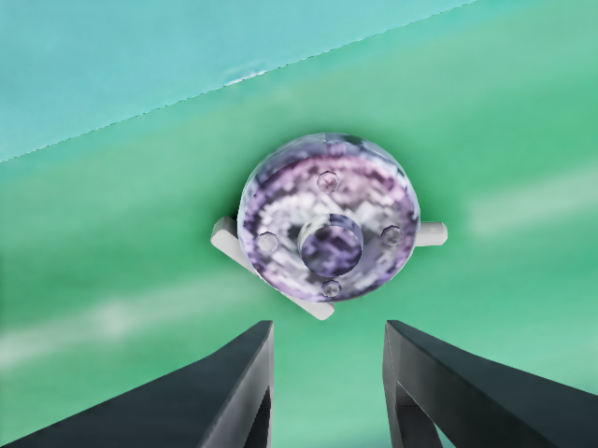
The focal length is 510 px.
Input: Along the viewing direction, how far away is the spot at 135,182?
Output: 0.150 meters.
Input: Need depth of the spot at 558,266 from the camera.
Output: 0.166 meters.
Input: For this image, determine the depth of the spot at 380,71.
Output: 0.134 meters.
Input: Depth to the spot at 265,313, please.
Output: 0.174 meters.
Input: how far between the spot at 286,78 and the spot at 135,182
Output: 0.053 meters.
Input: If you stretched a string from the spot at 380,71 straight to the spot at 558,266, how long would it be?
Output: 0.088 meters.
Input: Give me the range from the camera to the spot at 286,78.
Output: 0.135 meters.
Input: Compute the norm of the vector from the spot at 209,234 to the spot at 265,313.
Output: 0.035 meters.
